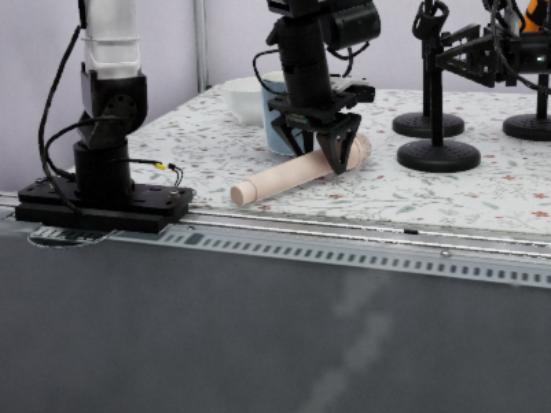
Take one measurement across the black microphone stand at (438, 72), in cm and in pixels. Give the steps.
Actual span ≈ 23.0 cm
Opposite edges: (438, 0), (438, 172)
Span in the image = 172 − 0 = 172 px
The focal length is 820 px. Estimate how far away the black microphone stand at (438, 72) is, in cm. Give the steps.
Depth = focal length × actual span / span in the image = 820 × 23.0 / 172 = 109.7 cm
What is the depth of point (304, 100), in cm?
100.9
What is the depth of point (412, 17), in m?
1.581
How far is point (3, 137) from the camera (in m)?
1.114
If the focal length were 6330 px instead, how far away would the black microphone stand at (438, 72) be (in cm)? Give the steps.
Depth = focal length × actual span / span in the image = 6330 × 23.0 / 172 = 846.5 cm
